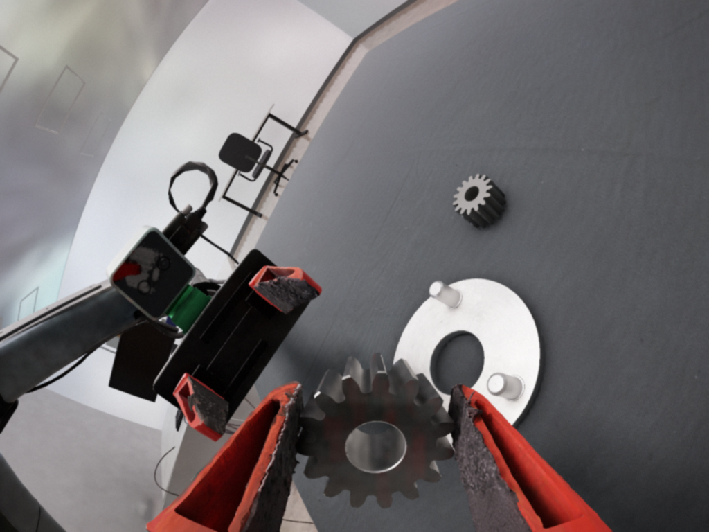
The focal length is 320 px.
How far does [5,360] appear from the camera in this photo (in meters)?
0.225

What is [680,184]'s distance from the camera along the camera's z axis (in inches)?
5.21

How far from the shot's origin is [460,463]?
6.9cm

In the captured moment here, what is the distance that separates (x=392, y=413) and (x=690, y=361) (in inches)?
6.93

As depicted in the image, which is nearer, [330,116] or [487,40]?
[487,40]

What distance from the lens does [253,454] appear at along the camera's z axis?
6.8 centimetres

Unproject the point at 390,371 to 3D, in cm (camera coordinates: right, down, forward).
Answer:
(1.1, 3.3, 9.9)

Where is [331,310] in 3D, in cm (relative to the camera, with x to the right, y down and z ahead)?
(-3.0, 5.8, 42.1)

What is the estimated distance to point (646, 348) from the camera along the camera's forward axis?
129mm

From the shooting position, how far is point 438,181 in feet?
1.143

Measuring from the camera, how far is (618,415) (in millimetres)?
127

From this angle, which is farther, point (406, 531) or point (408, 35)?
point (408, 35)

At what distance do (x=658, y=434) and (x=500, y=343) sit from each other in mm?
127

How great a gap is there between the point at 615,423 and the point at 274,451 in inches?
7.28

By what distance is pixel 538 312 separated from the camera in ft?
0.656

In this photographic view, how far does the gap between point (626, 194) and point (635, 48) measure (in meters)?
0.172

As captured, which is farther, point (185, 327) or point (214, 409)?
point (185, 327)

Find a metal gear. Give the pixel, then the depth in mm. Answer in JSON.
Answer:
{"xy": [349, 470], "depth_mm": 74}
